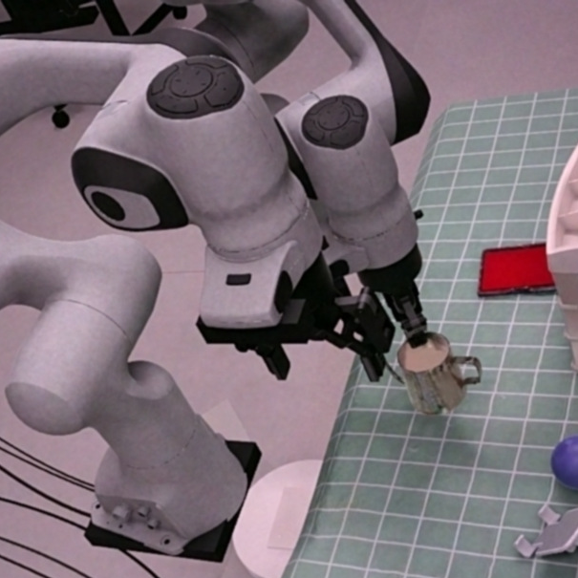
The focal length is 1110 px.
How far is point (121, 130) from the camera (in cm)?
83.4
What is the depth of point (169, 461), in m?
1.345
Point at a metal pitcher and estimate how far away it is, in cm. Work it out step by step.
Position in the image: (427, 375)
Endpoints: (402, 343), (463, 399)
Size in the image = sqrt((463 - 402)^2 + (399 - 343)^2) = 83 px
True size: about 10.0 cm
Distance = focal length * true size / size in the image = 1110 * 10.0 / 83 = 133.7 cm
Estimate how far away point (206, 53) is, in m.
0.895
